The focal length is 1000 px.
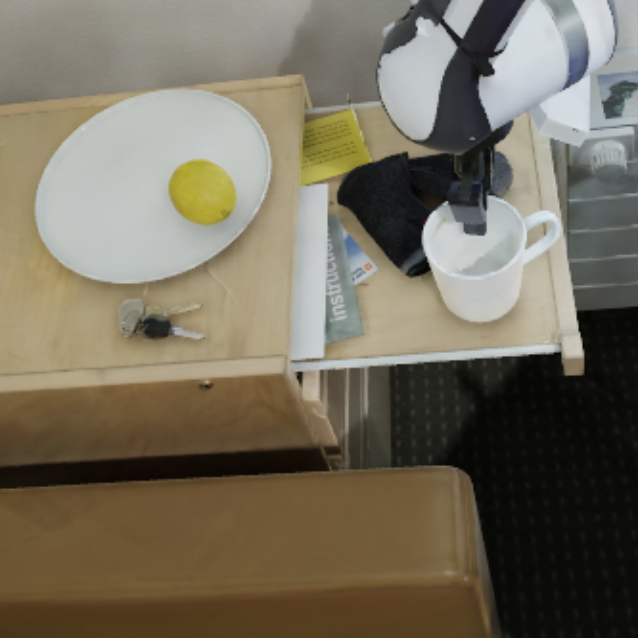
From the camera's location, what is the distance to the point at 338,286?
3.412ft

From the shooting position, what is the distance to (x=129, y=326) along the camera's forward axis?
1.01m

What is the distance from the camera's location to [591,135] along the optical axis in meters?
1.19

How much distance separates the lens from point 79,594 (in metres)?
0.94

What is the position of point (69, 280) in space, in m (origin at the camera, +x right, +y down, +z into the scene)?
(-0.261, -0.044, 1.069)

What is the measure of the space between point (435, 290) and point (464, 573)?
0.907ft

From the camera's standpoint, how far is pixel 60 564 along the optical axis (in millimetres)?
957

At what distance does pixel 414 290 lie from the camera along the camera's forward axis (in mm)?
1026

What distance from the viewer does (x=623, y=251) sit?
142.3cm

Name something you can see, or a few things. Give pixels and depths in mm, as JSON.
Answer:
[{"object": "white mug", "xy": [478, 296], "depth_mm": 930}, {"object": "grey-green booklet", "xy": [349, 319], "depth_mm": 1018}, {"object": "yellow lemon", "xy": [211, 194], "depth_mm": 1015}]

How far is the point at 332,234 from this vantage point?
3.521ft

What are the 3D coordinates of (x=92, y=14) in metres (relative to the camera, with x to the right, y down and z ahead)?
(-0.285, -0.384, 1.223)
